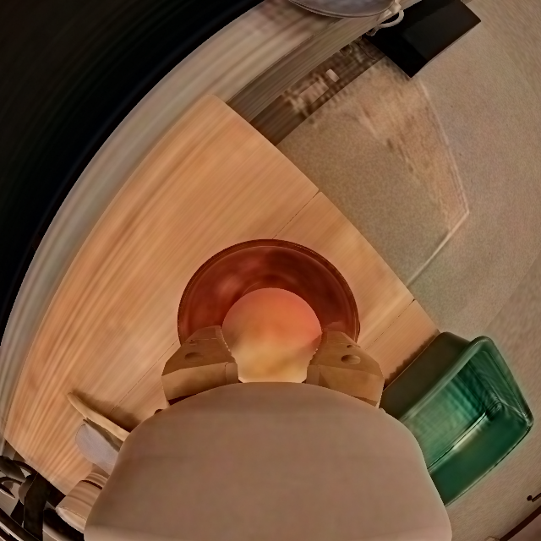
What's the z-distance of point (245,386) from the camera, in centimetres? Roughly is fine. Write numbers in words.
eight centimetres
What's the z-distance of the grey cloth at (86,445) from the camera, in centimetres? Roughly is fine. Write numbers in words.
thirty centimetres
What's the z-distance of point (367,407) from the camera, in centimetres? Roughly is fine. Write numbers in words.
seven centimetres
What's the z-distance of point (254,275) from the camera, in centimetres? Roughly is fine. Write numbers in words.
twenty-five centimetres
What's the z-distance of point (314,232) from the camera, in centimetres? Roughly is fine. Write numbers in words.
twenty-five centimetres
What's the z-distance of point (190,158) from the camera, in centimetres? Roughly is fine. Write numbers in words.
twenty-four centimetres
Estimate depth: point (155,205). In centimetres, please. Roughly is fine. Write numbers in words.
twenty-five centimetres
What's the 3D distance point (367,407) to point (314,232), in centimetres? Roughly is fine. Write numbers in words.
twenty centimetres
